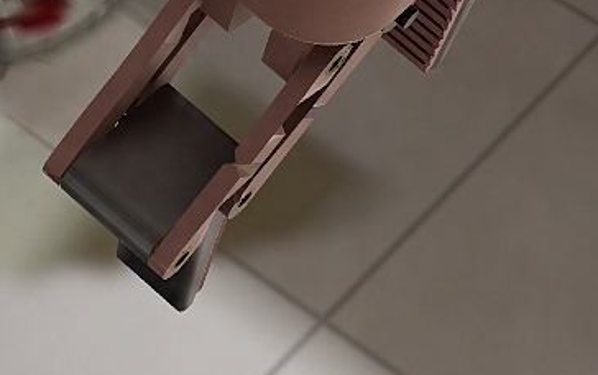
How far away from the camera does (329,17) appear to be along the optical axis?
13.57 inches

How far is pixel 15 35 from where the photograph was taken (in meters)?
1.745

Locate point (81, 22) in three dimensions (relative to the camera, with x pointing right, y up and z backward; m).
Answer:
(-0.192, 0.146, -1.766)

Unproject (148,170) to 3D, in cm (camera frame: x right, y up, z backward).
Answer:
(-2.8, 0.3, -37.8)

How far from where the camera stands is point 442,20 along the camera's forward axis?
465 mm

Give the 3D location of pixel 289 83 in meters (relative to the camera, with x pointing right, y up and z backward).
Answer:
(-0.002, 0.019, -0.364)

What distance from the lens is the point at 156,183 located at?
377mm

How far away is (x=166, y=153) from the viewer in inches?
14.98

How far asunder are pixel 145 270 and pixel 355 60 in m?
0.087

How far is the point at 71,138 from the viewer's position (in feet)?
1.233

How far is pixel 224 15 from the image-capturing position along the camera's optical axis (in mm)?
369

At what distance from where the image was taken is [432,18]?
1.538 feet

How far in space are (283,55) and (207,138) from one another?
2.9 cm

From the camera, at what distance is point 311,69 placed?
36.3 cm

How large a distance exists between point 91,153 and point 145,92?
0.017 metres
